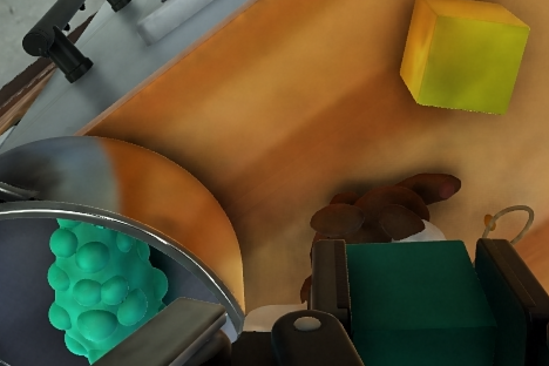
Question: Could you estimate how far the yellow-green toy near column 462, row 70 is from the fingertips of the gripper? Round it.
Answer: Approx. 3 inches

